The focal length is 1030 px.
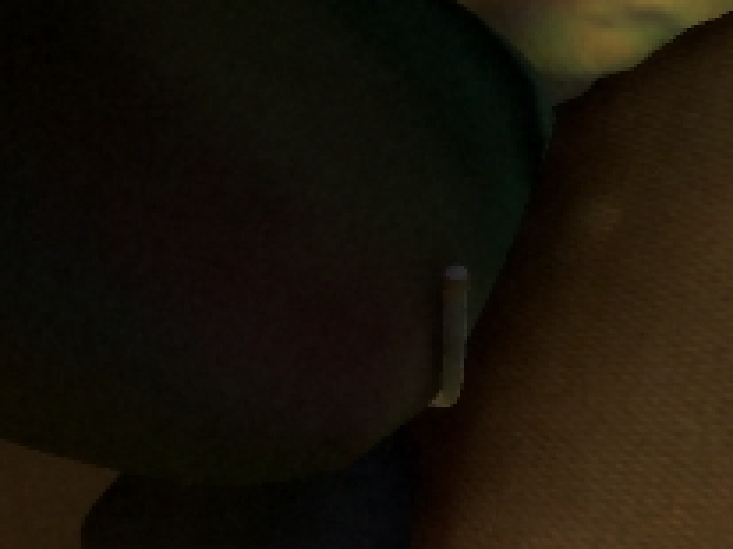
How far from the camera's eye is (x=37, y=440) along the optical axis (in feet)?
0.611

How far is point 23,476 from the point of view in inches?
21.34

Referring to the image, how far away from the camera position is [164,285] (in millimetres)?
169

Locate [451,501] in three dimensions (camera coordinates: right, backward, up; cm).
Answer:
(2.8, -33.7, -7.5)

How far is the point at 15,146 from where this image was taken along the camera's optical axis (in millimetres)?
163

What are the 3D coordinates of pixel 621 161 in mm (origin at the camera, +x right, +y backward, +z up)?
(84, -337, 37)

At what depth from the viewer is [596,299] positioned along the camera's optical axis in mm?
324

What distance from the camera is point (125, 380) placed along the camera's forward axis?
17.1cm

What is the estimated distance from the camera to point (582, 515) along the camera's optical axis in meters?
0.297

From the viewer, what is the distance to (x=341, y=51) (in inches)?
8.10

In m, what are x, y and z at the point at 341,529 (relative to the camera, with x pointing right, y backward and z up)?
(-0.008, -0.327, -0.082)

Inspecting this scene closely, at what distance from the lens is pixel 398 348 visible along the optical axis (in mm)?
200

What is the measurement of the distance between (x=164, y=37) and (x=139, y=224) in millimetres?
33
